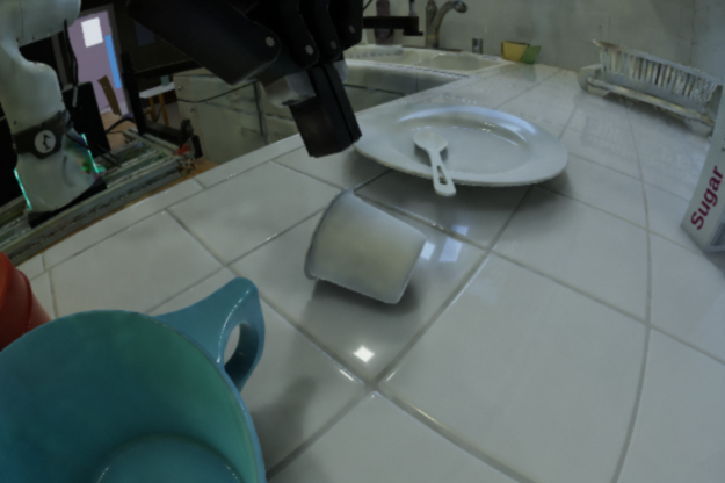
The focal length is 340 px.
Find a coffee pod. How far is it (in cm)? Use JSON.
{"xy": [336, 244], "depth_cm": 14.7}
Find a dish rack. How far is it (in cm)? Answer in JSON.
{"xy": [654, 73], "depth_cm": 43.7}
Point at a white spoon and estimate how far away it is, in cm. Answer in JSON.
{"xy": [435, 143], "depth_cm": 30.2}
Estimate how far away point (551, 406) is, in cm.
9.9
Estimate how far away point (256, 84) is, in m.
1.216
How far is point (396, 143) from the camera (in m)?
0.311
